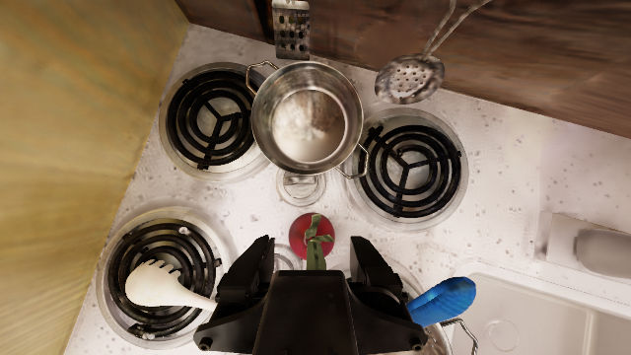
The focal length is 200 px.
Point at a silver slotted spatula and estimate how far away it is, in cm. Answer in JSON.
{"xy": [282, 10], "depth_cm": 13.8}
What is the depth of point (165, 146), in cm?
21.1
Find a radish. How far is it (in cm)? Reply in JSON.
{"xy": [304, 241], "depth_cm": 19.4}
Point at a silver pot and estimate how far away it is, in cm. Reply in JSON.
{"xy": [315, 109], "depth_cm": 20.9}
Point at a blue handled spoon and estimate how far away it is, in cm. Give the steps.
Position in the image: (445, 293)
Edge pixels: (435, 285), (452, 318)
Size in the image = √((452 - 435)² + (318 - 285)²) = 37 px
Real size ≈ 2.3 cm
Distance from the camera = focal length × real size / size in the image = 200 × 2.3 / 37 = 12.4 cm
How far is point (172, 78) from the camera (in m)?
0.233
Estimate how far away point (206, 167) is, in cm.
21.1
